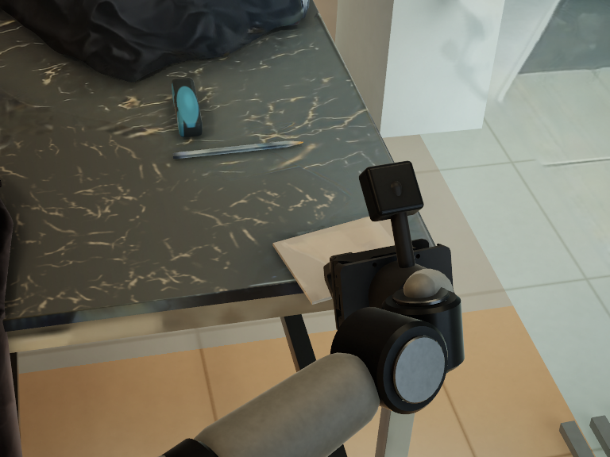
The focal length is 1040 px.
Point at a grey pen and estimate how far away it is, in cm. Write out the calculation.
Position in the image: (214, 152)
Edges: (172, 156), (303, 142)
Span in pixels = sqrt((303 - 172)^2 + (156 - 142)^2) = 132 px
True span: about 14.5 cm
Distance = focal length * true span / span in pixels = 1040 * 14.5 / 132 = 114.2 cm
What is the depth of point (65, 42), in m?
1.266
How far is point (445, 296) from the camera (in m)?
0.751
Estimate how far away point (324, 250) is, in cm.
101.1
